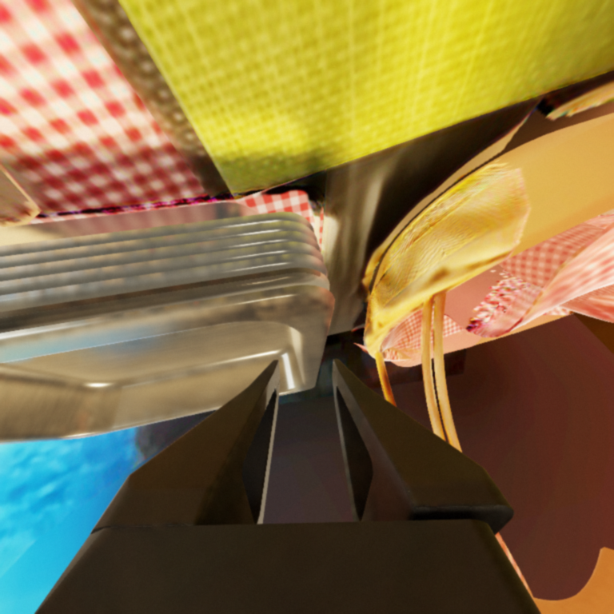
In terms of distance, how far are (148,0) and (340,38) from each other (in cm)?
7.4

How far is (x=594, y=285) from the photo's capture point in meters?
0.08

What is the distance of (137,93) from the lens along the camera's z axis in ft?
0.29

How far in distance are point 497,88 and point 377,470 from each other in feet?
0.65

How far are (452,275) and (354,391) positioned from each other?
0.10 m

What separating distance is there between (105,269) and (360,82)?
0.476 ft

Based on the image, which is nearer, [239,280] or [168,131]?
[239,280]

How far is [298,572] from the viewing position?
3.0cm

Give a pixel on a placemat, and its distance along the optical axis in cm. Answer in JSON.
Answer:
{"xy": [162, 110], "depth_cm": 9.5}

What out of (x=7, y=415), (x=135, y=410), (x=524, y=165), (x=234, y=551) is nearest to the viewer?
(x=234, y=551)

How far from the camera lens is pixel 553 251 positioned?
0.363 ft

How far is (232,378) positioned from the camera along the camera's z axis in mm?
290

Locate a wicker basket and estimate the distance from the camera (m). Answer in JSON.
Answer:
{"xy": [475, 211], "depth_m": 0.120}

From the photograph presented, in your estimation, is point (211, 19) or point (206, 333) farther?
point (206, 333)

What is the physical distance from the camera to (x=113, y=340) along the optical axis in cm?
7.5

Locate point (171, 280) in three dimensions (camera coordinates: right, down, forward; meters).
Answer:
(-0.052, -0.010, 0.075)

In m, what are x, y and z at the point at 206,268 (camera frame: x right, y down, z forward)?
(-0.039, -0.015, 0.076)

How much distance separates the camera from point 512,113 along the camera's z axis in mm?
128

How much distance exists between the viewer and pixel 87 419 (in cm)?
25.4
